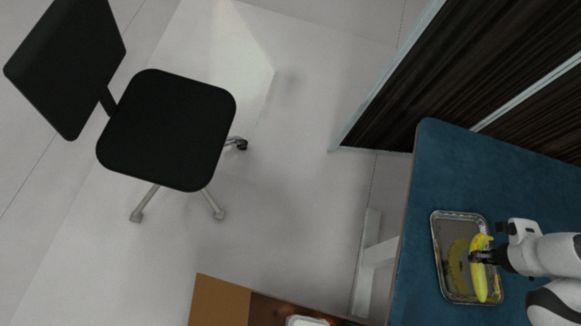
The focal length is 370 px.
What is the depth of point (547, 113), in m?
1.50
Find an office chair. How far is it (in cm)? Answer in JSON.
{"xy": [177, 137], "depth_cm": 140.2}
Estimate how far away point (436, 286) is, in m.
1.04
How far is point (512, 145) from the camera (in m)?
1.29
